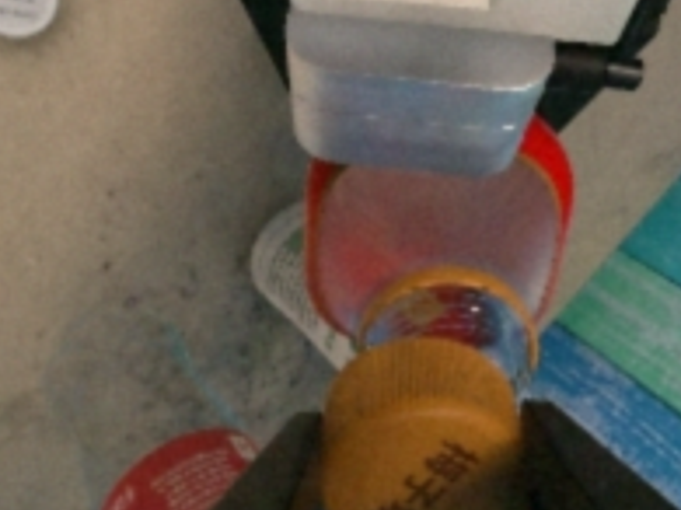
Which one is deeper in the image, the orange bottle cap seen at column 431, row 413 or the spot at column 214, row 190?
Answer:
the spot at column 214, row 190
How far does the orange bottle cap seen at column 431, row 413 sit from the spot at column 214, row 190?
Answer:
276 mm
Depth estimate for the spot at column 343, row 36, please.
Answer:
102 mm
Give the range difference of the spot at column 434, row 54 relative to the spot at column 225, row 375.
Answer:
-315 mm
